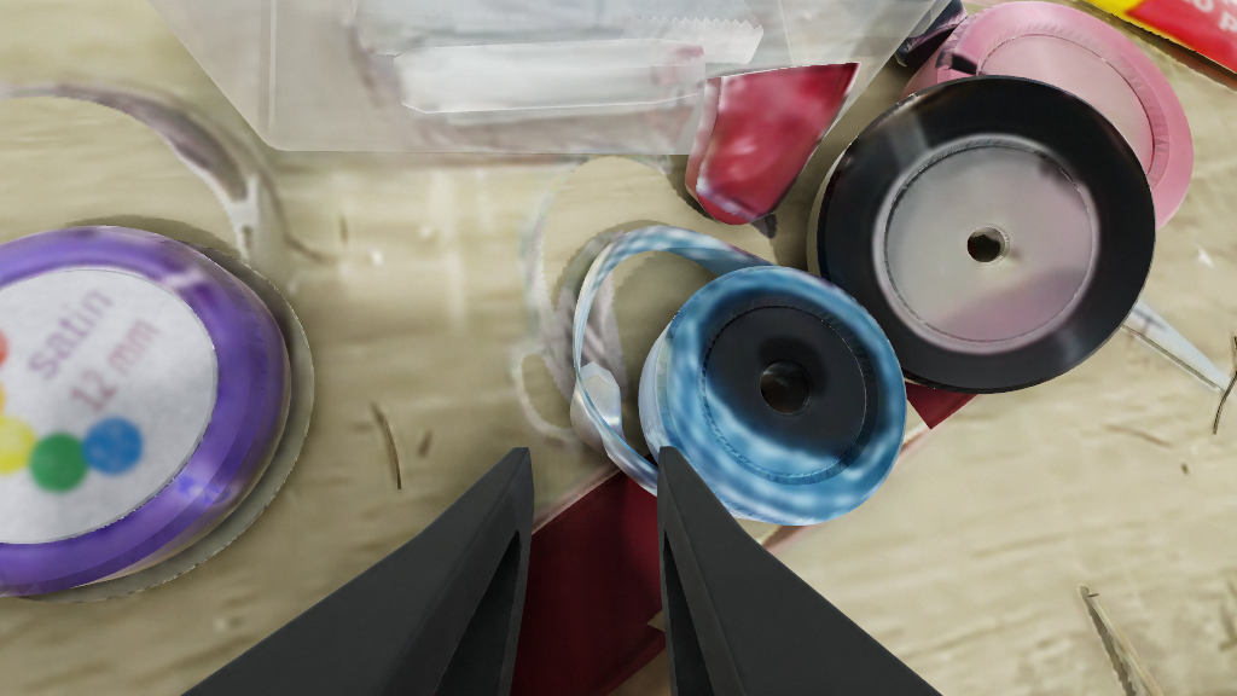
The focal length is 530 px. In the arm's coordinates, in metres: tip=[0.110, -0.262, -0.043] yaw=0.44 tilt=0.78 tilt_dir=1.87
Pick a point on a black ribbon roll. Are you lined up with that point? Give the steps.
Black ribbon roll: at (1034, 206)
Going straight down, the gripper lands at: (587, 474)
Error right in the image ≈ 0.097 m
Error up in the image ≈ 0.057 m
Image right, in the arm's axes = (cos(yaw), sin(yaw)) = (cos(0.44), sin(0.44)) = (0.905, 0.426)
Image up, in the arm's axes = (-sin(yaw), cos(yaw)) = (-0.426, 0.905)
Move = error right · image right + error up · image up = 0.097 · (0.905, 0.426) + 0.057 · (-0.426, 0.905) = (0.064, 0.093) m
New position = tip + move = (0.110, -0.262) + (0.064, 0.093) = (0.174, -0.169) m
Distance to move = √(0.064² + 0.093²) = 0.113 m
Lined up (within 0.02 m)? 0.113 ≥ 0.02, so no
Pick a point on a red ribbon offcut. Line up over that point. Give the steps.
Red ribbon offcut: at (773, 127)
Going straight down, the gripper lands at: (587, 474)
Error right in the image ≈ 0.035 m
Error up in the image ≈ 0.070 m
Image right, in the arm's axes = (cos(yaw), sin(yaw)) = (cos(0.44), sin(0.44)) = (0.905, 0.426)
Image up, in the arm's axes = (-sin(yaw), cos(yaw)) = (-0.426, 0.905)
Move = error right · image right + error up · image up = 0.035 · (0.905, 0.426) + 0.070 · (-0.426, 0.905) = (0.002, 0.078) m
New position = tip + move = (0.110, -0.262) + (0.002, 0.078) = (0.112, -0.184) m
Distance to move = √(0.002² + 0.078²) = 0.078 m
Already lined up (within 0.02 m)? 0.078 ≥ 0.02, so no
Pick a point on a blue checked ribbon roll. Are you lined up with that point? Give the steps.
Blue checked ribbon roll: at (816, 389)
Going straight down, the gripper lands at: (587, 474)
Error right in the image ≈ 0.044 m
Error up in the image ≈ 0.016 m
Image right, in the arm's axes = (cos(yaw), sin(yaw)) = (cos(0.44), sin(0.44)) = (0.905, 0.426)
Image up, in the arm's axes = (-sin(yaw), cos(yaw)) = (-0.426, 0.905)
Move = error right · image right + error up · image up = 0.044 · (0.905, 0.426) + 0.016 · (-0.426, 0.905) = (0.033, 0.033) m
New position = tip + move = (0.110, -0.262) + (0.033, 0.033) = (0.143, -0.229) m
Distance to move = √(0.033² + 0.033²) = 0.047 m
Lined up (within 0.02 m)? 0.047 ≥ 0.02, so no
